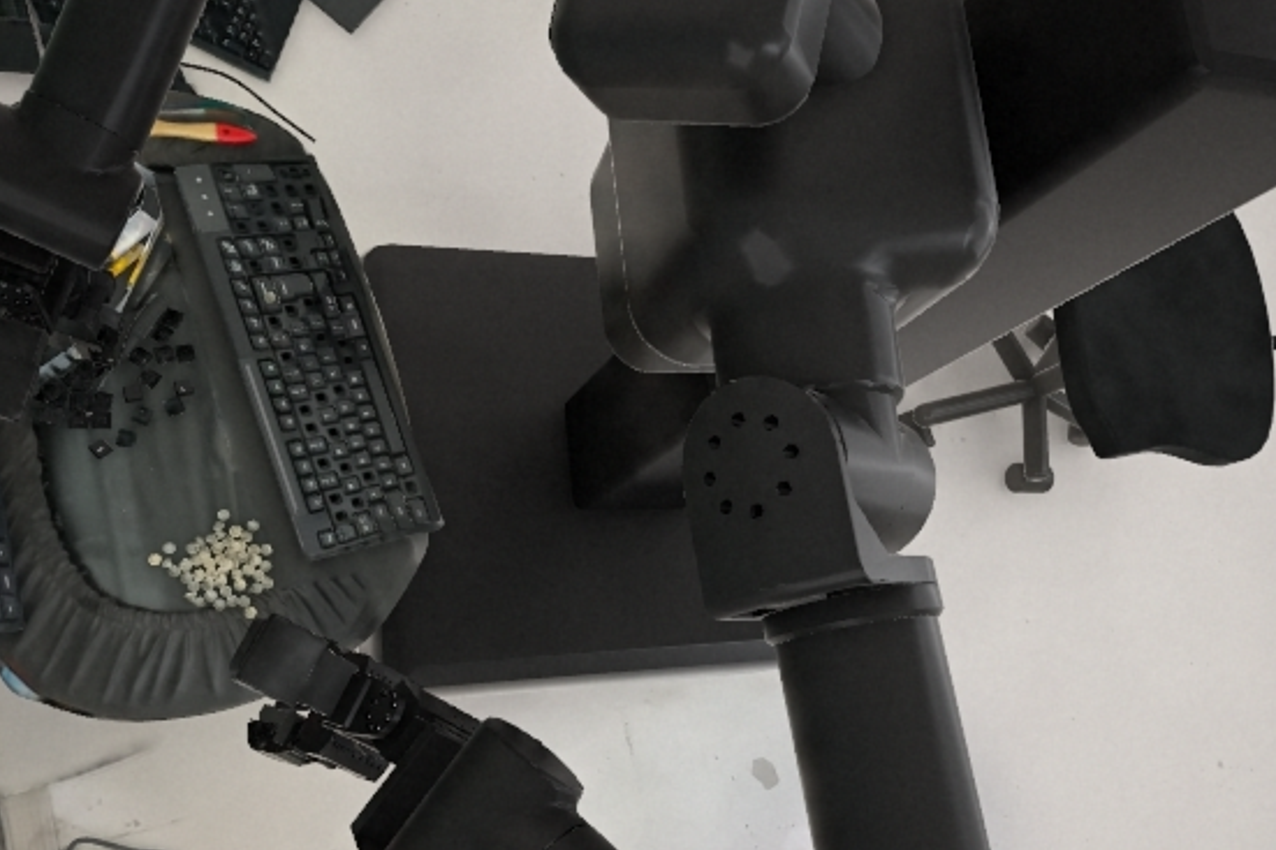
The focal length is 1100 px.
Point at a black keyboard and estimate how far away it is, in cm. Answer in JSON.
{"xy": [348, 385], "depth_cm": 113.4}
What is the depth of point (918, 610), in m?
0.533
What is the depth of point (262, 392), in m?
1.103
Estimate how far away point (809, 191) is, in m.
0.544
